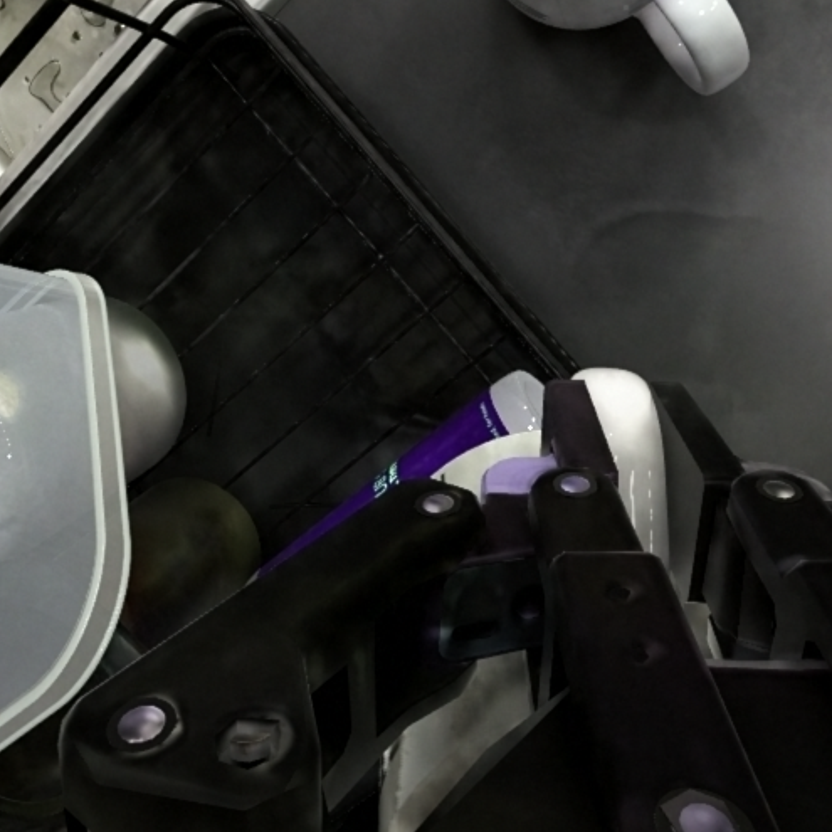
How far must you still advance to be level with the black dish rack seen at [150, 31]?
Answer:
18.7 centimetres
Side offset from my fingertips to the black dish rack seen at [150, 31]?
Answer:
13.4 centimetres to the left
